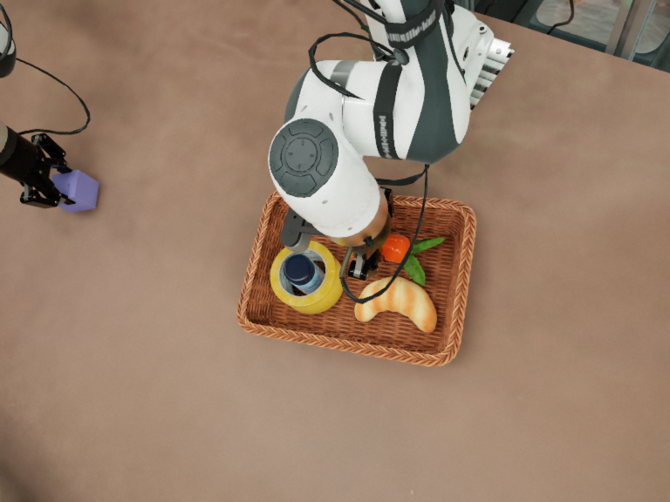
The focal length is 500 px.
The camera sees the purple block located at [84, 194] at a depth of 0.985 meters.
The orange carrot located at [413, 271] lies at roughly 0.747 meters from the camera.
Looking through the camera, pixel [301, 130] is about 0.450 meters away.
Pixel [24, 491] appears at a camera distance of 0.852 meters.
